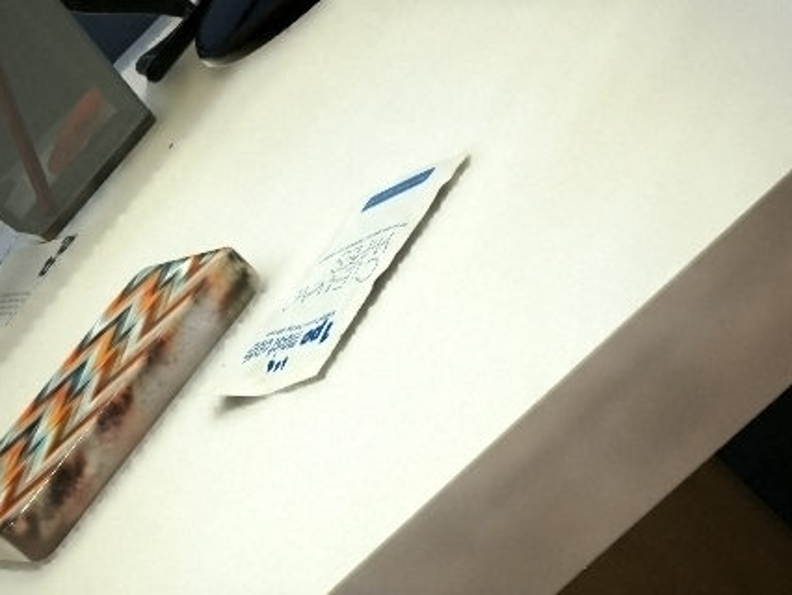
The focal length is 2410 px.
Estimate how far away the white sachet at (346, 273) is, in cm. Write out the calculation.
Real size: about 8.1 cm
Edge pixels: (246, 395), (442, 158)
Size in the image = sqrt((442 - 246)^2 + (395 - 158)^2) = 308 px
Depth = focal length * real size / size in the image = 2410 * 8.1 / 308 = 63.4 cm
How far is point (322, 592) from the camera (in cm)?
48.5
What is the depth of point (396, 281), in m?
0.593
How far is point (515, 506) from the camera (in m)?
0.479
